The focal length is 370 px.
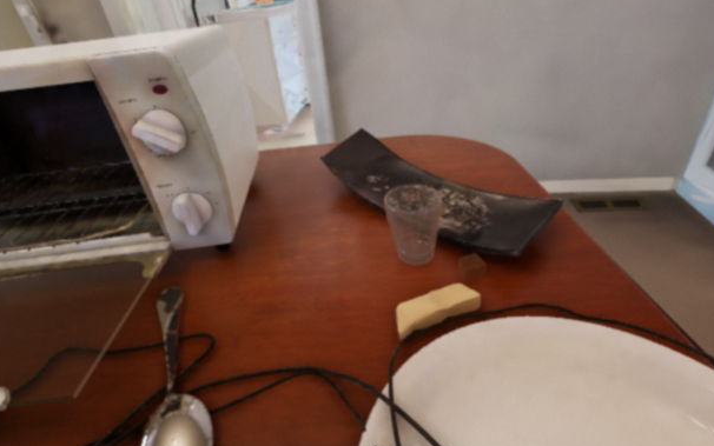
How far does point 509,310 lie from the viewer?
0.292 metres

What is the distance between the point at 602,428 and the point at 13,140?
71.8 cm

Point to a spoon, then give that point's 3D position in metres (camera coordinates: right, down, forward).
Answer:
(171, 419), at (-0.114, 0.121, 0.225)

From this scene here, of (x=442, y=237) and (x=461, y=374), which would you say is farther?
(x=442, y=237)

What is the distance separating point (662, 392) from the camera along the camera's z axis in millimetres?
213

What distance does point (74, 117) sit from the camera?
0.490m

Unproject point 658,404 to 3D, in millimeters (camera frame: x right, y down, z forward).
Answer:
(170, 103, 212)

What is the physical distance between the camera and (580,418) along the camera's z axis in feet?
0.708

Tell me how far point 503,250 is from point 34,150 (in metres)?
0.623

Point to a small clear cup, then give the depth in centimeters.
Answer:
[407,220], 31.5 centimeters

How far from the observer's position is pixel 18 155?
51.5 cm

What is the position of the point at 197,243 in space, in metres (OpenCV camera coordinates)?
(-0.160, 0.020, 0.369)

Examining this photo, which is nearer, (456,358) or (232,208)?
(456,358)

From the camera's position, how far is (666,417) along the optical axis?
0.207 meters

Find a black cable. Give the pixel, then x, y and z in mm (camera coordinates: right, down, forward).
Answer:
[203, 386], at (-107, 115, 256)

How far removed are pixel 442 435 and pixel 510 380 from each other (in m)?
0.058

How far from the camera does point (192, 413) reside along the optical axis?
0.753 feet

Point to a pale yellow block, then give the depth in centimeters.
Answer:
(415, 308), 28.2 centimeters

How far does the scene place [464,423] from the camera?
0.218 metres

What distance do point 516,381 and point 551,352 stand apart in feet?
0.099

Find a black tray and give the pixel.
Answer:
(517, 224)

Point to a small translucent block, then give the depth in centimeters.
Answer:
(467, 267), 31.9 centimeters

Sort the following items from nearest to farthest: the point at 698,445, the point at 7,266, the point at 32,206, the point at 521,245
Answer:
1. the point at 698,445
2. the point at 521,245
3. the point at 7,266
4. the point at 32,206
